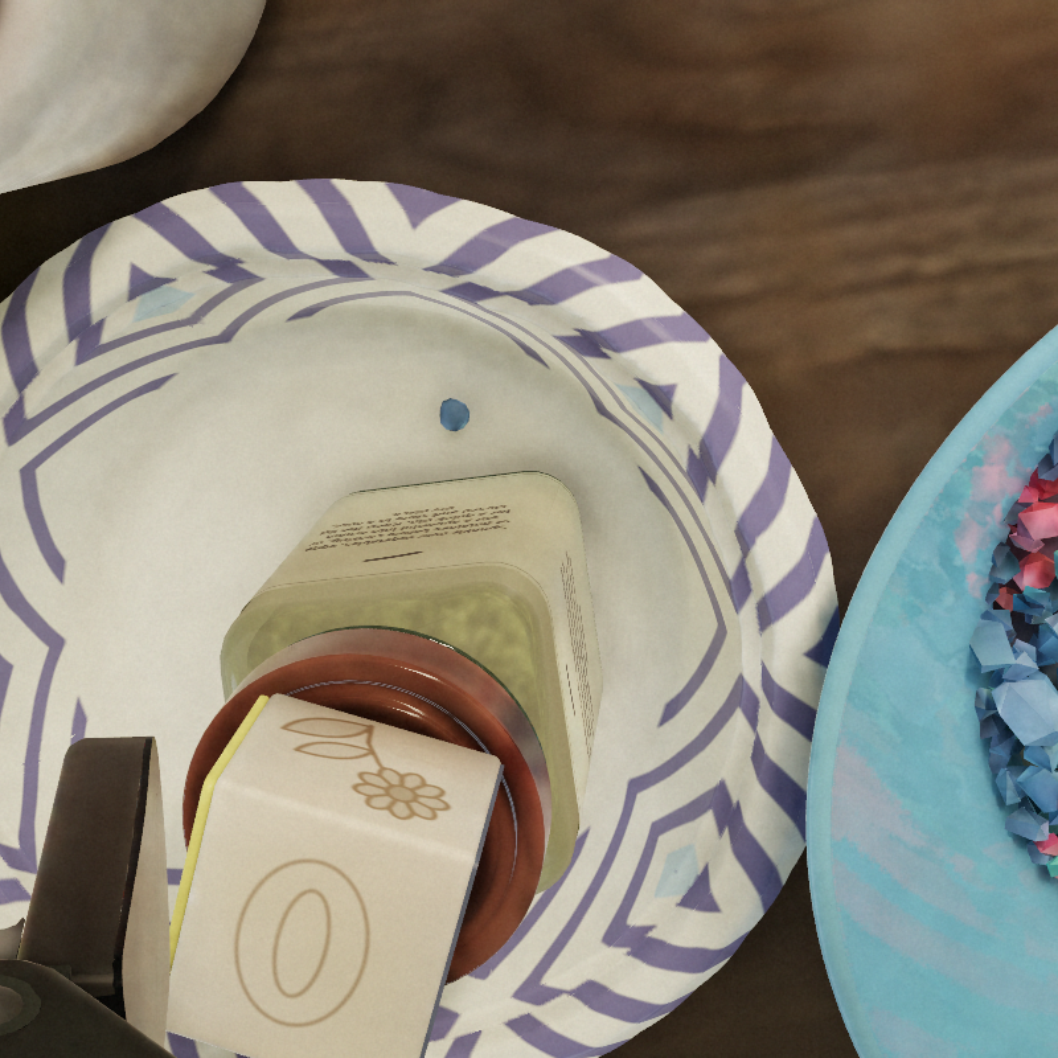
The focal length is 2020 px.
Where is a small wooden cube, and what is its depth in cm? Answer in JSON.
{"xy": [322, 944], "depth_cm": 21.0}
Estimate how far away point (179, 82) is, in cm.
29.5
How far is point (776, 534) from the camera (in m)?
0.287
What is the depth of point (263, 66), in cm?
32.8
